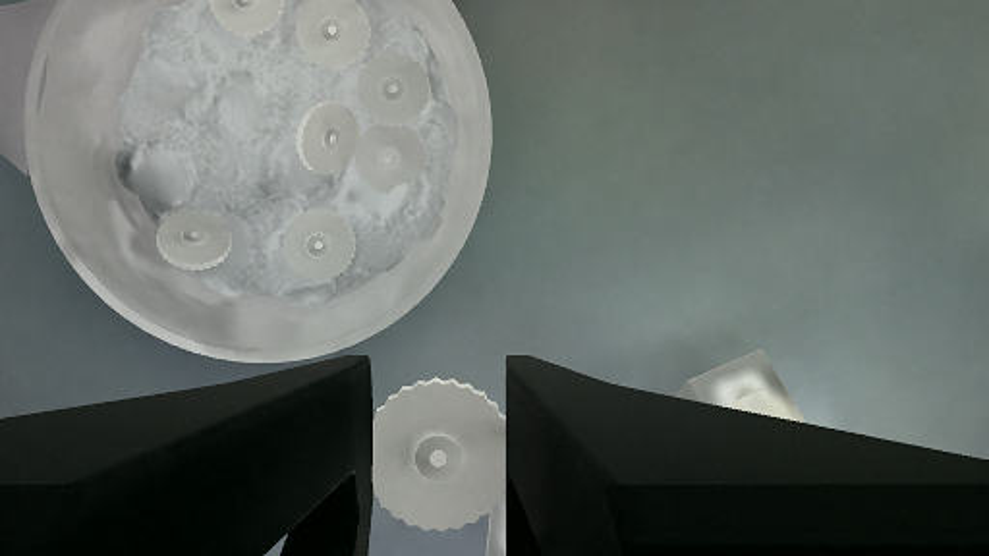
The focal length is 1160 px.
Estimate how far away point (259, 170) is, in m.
0.252
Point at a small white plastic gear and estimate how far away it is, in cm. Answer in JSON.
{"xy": [418, 431], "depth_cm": 12.0}
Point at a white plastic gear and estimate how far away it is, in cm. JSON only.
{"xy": [404, 99], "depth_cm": 25.0}
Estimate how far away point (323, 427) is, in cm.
9.0
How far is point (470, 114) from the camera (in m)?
0.239
